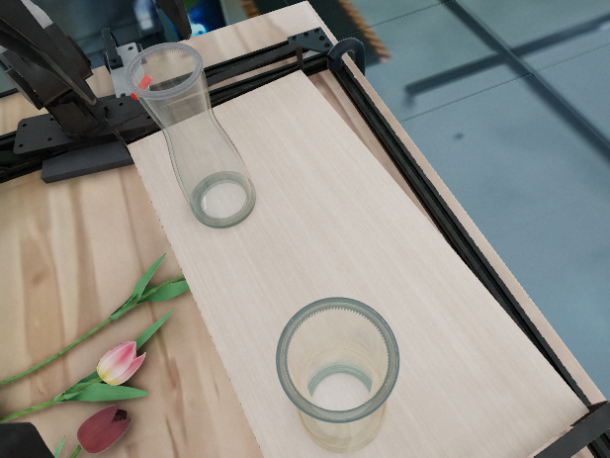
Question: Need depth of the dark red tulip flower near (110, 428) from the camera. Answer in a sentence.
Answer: The dark red tulip flower near (110, 428) appears at a camera distance of 40.2 cm.

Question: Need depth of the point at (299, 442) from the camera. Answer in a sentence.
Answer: The point at (299, 442) appears at a camera distance of 27.3 cm.

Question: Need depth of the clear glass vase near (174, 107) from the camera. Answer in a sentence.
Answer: The clear glass vase near (174, 107) appears at a camera distance of 24.9 cm.

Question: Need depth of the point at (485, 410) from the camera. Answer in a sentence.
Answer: The point at (485, 410) appears at a camera distance of 27.2 cm.

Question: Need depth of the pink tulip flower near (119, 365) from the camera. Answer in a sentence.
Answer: The pink tulip flower near (119, 365) appears at a camera distance of 42.9 cm.

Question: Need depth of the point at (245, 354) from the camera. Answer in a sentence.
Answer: The point at (245, 354) appears at a camera distance of 30.5 cm.

